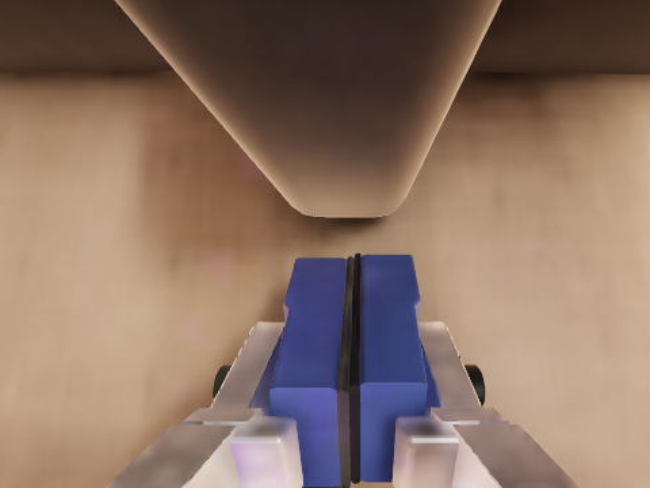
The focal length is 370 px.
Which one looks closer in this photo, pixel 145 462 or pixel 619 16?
pixel 145 462

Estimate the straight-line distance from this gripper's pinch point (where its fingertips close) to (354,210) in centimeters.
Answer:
2.1

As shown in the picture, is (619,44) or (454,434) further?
(619,44)

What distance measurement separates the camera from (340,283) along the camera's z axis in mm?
66

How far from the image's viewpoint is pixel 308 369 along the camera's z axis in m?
0.049

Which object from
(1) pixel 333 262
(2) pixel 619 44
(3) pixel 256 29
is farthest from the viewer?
(2) pixel 619 44

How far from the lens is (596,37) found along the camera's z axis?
0.092 m

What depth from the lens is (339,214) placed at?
0.096 meters

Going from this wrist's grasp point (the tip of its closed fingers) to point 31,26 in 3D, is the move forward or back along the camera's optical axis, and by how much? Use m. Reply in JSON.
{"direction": "forward", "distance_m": 0.023}

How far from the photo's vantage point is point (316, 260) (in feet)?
0.244

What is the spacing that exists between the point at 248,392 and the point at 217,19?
4.0cm

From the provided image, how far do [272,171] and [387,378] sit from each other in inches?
1.46

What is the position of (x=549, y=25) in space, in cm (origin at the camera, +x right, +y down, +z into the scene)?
(5.7, -5.6, 9.0)

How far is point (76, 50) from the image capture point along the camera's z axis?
0.374 feet

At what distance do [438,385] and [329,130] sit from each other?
3.5 cm

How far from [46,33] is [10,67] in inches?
1.11

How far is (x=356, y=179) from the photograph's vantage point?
0.210 ft

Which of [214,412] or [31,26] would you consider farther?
[31,26]

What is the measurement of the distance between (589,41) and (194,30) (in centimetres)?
11.1

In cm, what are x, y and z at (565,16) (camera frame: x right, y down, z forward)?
(5.9, -5.6, 8.6)

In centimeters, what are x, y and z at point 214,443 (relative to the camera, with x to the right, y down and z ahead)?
(-1.2, 2.2, 4.2)

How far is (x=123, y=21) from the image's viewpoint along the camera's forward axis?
0.328 ft

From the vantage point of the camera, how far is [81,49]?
0.371 feet

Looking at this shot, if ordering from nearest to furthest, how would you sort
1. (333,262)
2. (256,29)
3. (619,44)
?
(256,29), (333,262), (619,44)

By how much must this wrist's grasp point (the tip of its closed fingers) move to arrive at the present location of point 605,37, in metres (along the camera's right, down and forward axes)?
(0.068, -0.065, 0.011)

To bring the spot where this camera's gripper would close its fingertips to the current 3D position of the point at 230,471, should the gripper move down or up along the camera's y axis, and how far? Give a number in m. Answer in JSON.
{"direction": "down", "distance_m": 0.016}

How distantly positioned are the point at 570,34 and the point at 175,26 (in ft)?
0.349
